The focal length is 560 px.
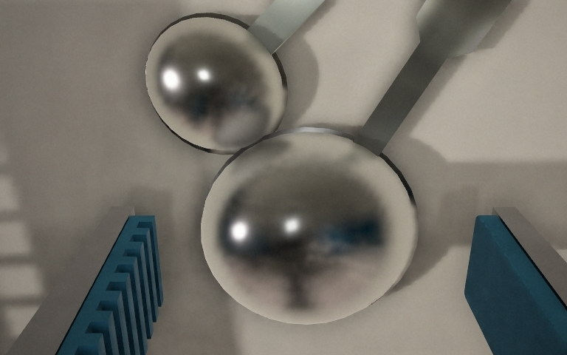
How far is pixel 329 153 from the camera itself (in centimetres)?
9.4

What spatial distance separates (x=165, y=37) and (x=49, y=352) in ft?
0.169

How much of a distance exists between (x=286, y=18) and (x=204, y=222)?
3.7cm

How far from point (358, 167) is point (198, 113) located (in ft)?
0.092

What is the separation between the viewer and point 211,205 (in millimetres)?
96

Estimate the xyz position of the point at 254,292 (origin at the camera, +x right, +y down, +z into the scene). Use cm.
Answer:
(-0.5, 1.9, 9.5)

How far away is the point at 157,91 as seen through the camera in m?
0.092

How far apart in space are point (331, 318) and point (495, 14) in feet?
0.194

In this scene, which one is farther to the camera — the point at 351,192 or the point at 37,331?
the point at 351,192

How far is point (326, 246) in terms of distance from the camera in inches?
3.57

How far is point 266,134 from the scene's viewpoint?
10.1 cm

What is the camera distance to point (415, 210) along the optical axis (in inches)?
4.12

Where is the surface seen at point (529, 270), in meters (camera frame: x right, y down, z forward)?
(0.033, 0.012, 0.075)

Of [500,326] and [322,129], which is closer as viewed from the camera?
[500,326]

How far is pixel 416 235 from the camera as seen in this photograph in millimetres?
106

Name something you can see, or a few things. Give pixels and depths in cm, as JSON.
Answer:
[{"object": "measuring spoon", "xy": [272, 203], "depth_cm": 9.0}]

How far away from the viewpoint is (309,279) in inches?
3.64
